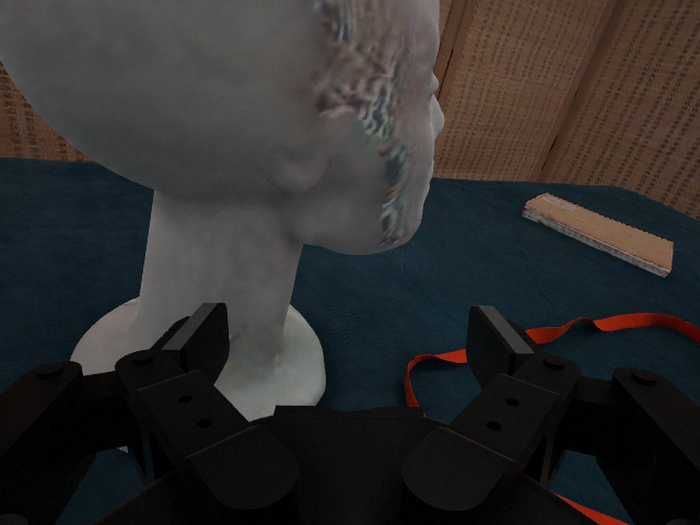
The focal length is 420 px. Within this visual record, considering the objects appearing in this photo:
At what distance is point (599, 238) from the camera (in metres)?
0.604

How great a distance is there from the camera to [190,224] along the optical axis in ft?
0.619

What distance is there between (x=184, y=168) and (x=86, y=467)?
10.2 centimetres

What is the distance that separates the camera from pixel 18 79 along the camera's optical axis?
0.472 feet

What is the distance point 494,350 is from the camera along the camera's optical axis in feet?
0.398

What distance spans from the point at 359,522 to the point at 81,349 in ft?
0.801

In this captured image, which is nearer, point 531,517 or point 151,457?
point 531,517

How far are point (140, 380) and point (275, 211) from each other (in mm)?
111

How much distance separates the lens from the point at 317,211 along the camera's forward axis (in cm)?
18.8

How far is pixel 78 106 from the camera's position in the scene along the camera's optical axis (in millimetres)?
139

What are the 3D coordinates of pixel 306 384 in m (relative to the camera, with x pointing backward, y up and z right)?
(-0.255, -0.075, -0.026)

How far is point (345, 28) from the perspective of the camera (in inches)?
5.47

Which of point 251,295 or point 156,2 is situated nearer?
point 156,2

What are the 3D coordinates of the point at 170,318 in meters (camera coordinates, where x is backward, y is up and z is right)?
(-0.211, -0.029, -0.091)

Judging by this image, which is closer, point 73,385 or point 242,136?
point 73,385

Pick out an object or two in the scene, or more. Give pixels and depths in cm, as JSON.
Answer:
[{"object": "brown spiral notebook", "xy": [605, 230], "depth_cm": 64.6}, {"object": "orange lanyard", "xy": [644, 321], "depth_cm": 43.8}]

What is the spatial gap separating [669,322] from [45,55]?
1.800 ft

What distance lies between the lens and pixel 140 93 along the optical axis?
133 mm
